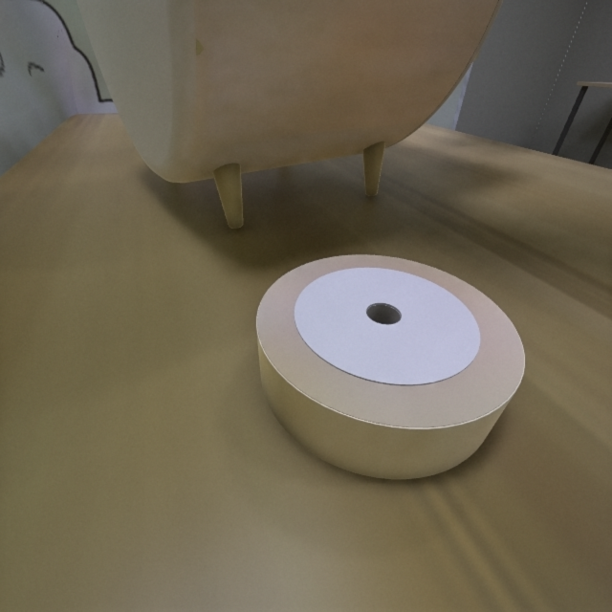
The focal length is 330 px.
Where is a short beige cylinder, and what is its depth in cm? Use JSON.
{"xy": [398, 406], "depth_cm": 7.4}
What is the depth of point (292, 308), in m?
0.102
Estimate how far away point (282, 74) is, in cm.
13.7
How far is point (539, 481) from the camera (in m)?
0.085
